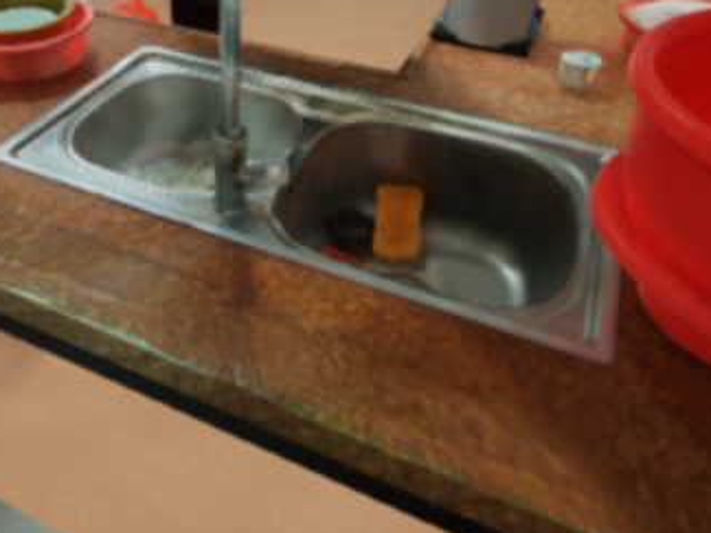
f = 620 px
depth at the spot at [409, 216] - 1.017 m
depth reading for the spot at [365, 174] - 1.045 m
depth separation the red tub at [655, 281] to the spot at [501, 316] - 0.113 m
camera range to the spot at [488, 25] - 1.131 m
shallower of the spot at [582, 297] and the spot at [661, 137] - the spot at [661, 137]
camera-to-spot at [150, 93] distance - 1.032 m
